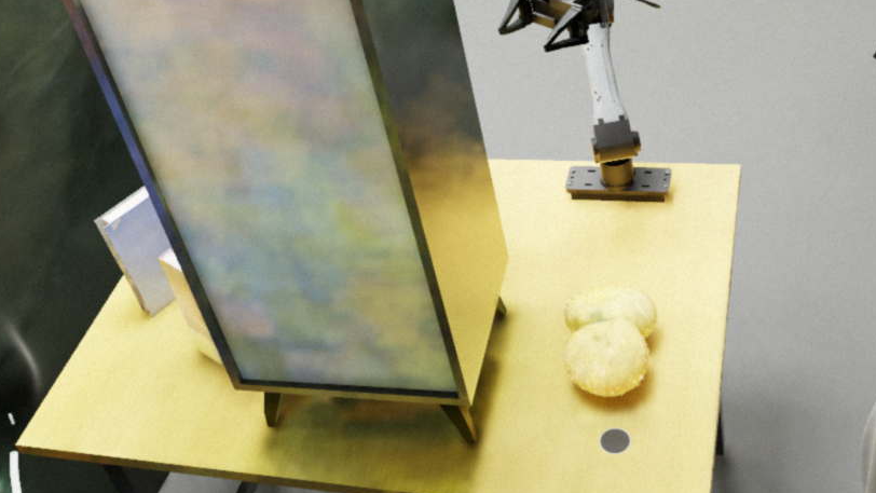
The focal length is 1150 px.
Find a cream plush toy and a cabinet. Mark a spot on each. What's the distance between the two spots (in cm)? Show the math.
Cream plush toy: at (624, 329), depth ~ 182.8 cm
Cabinet: at (320, 183), depth ~ 154.1 cm
Gap across the image ~ 52.3 cm
Depth gap = 182.8 - 154.1 = 28.7 cm
Total distance = sqrt(gap across the image**2 + depth gap**2) = sqrt(52.3**2 + 28.7**2) = 59.7 cm
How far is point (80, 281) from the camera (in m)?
2.566
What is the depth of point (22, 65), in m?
2.485
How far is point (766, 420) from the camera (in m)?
2.628
